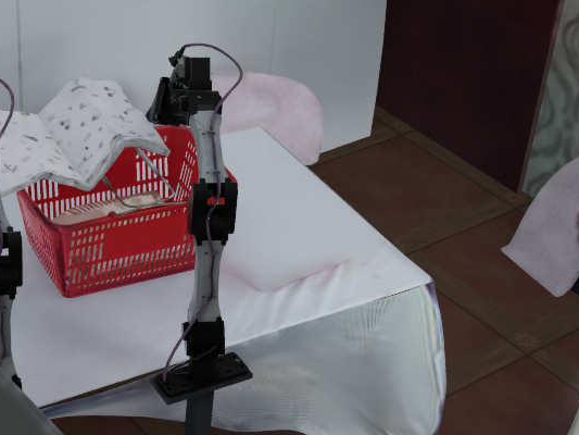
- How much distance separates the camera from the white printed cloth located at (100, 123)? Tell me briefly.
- Around 3.17 m.
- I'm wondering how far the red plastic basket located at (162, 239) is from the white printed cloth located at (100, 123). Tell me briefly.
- It's about 0.34 m.
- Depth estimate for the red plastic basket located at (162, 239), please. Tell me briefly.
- The camera is 3.36 m from the red plastic basket located at (162, 239).
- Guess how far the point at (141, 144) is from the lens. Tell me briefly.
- Looks like 3.13 m.
